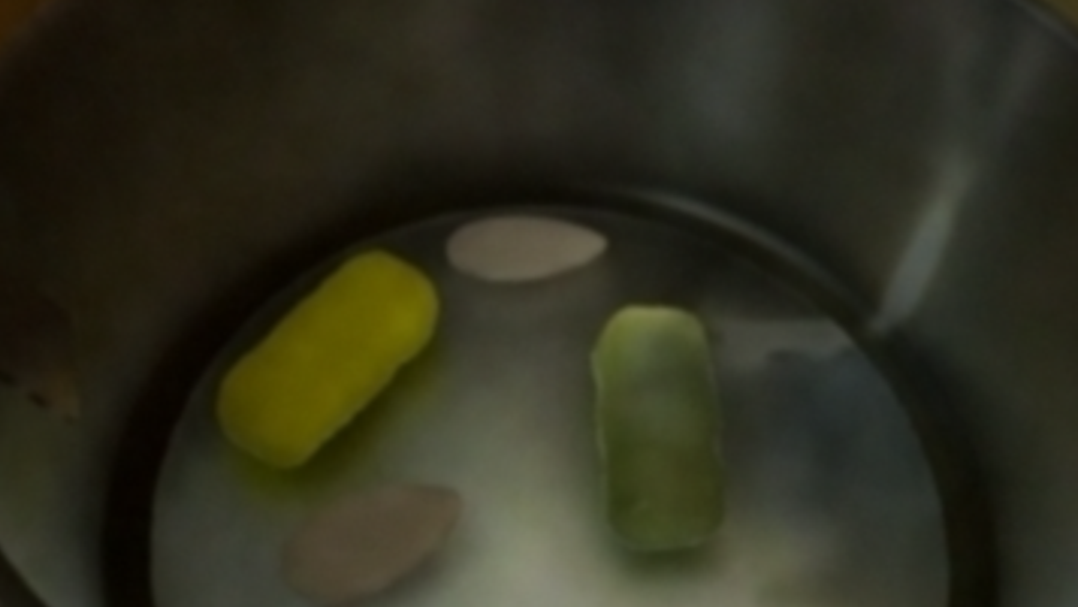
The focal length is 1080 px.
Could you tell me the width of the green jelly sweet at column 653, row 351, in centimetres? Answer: 1.1
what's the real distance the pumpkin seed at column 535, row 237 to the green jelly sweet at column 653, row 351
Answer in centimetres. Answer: 2.2
